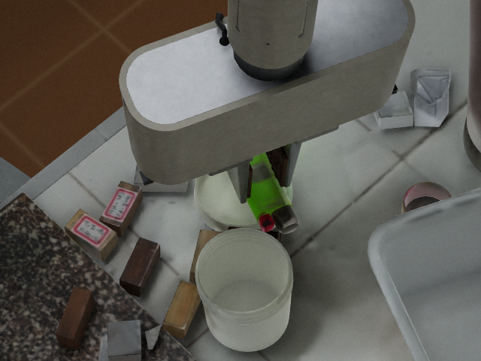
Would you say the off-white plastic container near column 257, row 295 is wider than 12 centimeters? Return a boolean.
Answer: false
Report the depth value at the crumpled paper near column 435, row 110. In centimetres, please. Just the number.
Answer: 97.1
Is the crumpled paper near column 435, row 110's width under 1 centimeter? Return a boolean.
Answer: false
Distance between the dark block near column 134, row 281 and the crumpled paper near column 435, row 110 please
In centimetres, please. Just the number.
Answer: 22.7
